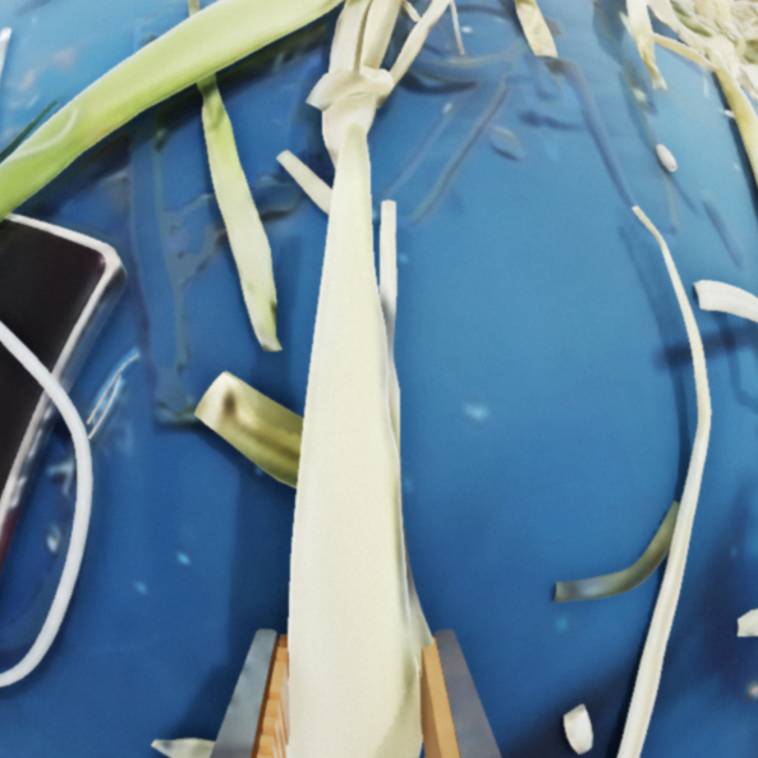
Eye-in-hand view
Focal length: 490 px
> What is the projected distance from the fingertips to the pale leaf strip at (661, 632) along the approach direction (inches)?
Approximately 0.6 inches
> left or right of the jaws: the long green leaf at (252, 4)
Left
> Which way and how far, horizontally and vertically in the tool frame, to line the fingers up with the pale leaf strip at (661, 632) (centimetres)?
Right: 8.8 centimetres; down: 1.7 centimetres
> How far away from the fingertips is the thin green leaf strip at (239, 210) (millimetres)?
Approximately 124 millimetres
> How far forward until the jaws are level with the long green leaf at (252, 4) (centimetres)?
Approximately 9.4 centimetres
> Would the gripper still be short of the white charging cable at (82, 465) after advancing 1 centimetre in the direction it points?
Yes
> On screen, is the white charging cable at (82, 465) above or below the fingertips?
Above
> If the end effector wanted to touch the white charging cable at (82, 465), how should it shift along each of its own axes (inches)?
Left: 2.8 inches; up: 1.2 inches; forward: 1.2 inches
